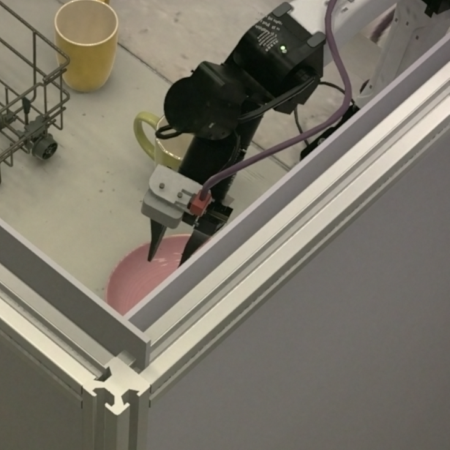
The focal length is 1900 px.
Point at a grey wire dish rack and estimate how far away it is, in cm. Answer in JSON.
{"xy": [49, 148], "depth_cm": 233.3}
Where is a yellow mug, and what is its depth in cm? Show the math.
Position in the image: (95, 27)
Opposite edges: (54, 40), (117, 40)
Size in pixels = 117 − 54 = 63 px
True size ≈ 7.9 cm
Depth = focal length × true size ÷ size in pixels = 1900 × 7.9 ÷ 63 = 238.3 cm
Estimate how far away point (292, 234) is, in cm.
122.2
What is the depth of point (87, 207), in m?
2.318
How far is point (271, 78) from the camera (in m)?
1.900
